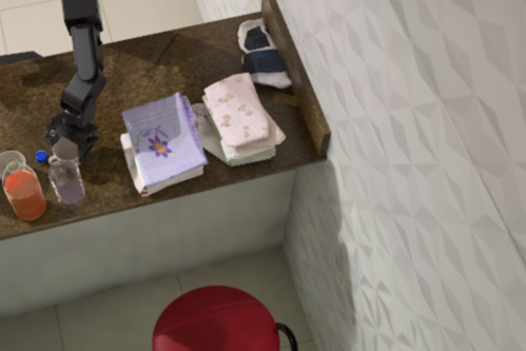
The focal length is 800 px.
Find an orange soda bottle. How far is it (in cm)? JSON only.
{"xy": [17, 182], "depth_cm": 185.8}
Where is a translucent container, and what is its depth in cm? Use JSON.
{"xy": [63, 183], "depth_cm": 204.2}
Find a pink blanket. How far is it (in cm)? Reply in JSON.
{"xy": [228, 100], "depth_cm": 206.4}
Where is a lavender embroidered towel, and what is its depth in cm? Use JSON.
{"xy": [149, 129], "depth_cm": 203.1}
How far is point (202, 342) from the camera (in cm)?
217.6
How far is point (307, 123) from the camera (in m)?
2.161
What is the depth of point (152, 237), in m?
2.626
